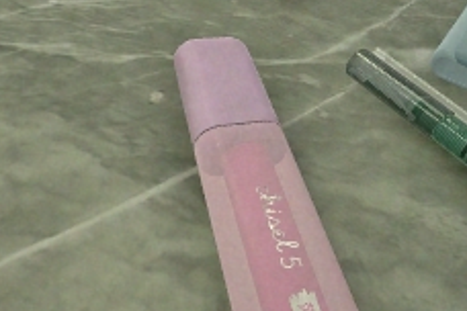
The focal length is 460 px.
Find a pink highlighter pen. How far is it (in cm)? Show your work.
Pixel: (289, 305)
Edges: (229, 302), (335, 258)
Apparent size = √((335 − 229)² + (302 − 258)²) = 115 px
Physical size ≈ 2.3 cm
Distance from the camera = focal length × physical size ÷ apparent size = 460 × 2.3 ÷ 115 = 9.2 cm
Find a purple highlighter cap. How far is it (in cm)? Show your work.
Pixel: (205, 89)
Edges: (180, 97), (259, 76)
Apparent size = √((259 − 180)² + (97 − 76)²) = 82 px
Physical size ≈ 2.3 cm
Distance from the camera = focal length × physical size ÷ apparent size = 460 × 2.3 ÷ 82 = 12.9 cm
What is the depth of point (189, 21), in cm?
18.8
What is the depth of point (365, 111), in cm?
15.7
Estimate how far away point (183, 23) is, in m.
0.19
